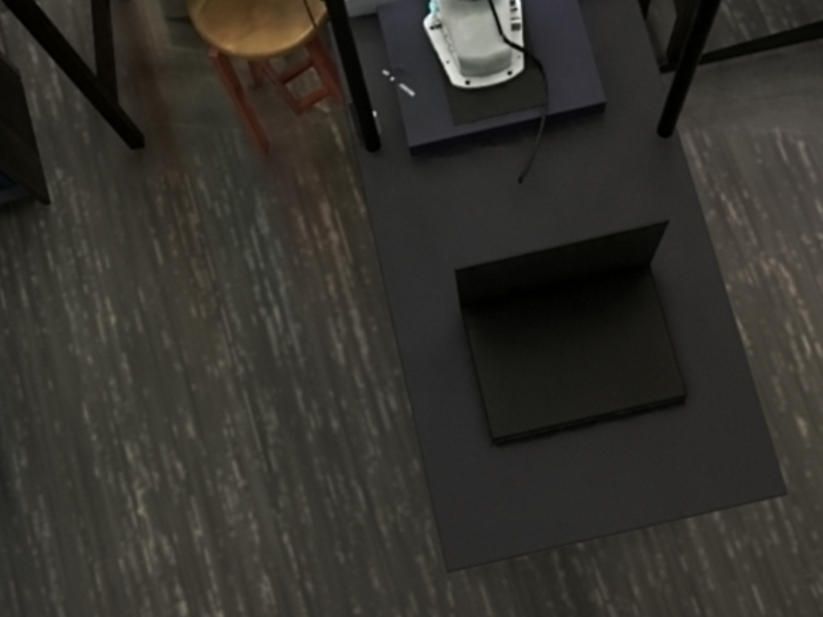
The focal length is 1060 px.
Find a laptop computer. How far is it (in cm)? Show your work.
Location: (525, 309)
Edges: (472, 355), (663, 311)
Size in the image = √((663 − 472)² + (355 − 311)²) = 196 px
Actual size ≈ 34.8 cm
Depth = focal length × actual size / size in the image = 1060 × 34.8 / 196 = 188.2 cm
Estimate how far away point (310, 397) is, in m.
2.82
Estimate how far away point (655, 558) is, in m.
2.67
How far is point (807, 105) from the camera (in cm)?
291.2
